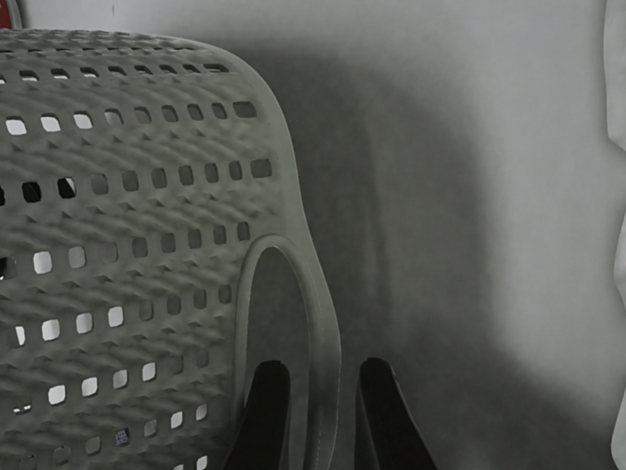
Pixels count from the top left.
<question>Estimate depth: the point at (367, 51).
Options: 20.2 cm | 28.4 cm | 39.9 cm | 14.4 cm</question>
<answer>14.4 cm</answer>
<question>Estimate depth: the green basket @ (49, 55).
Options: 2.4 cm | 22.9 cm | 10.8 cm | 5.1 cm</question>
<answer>10.8 cm</answer>
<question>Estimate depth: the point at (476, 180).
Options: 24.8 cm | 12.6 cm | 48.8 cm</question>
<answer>12.6 cm</answer>
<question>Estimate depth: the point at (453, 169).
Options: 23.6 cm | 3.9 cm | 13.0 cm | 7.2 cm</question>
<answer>13.0 cm</answer>
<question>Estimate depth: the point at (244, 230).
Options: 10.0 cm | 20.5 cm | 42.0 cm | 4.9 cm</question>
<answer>20.5 cm</answer>
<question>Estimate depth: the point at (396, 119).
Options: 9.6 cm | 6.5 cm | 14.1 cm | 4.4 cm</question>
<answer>14.1 cm</answer>
